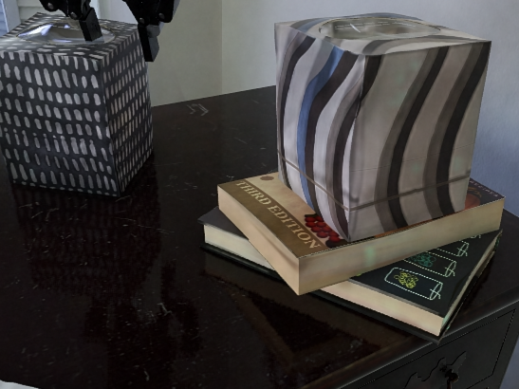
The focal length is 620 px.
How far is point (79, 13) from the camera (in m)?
0.524
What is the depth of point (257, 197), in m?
0.496
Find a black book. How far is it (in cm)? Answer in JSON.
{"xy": [431, 291], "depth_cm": 45.3}
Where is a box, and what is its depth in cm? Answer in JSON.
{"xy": [56, 124], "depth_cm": 55.2}
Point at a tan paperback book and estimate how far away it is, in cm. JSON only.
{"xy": [267, 222], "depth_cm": 46.4}
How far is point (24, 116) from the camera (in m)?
0.551
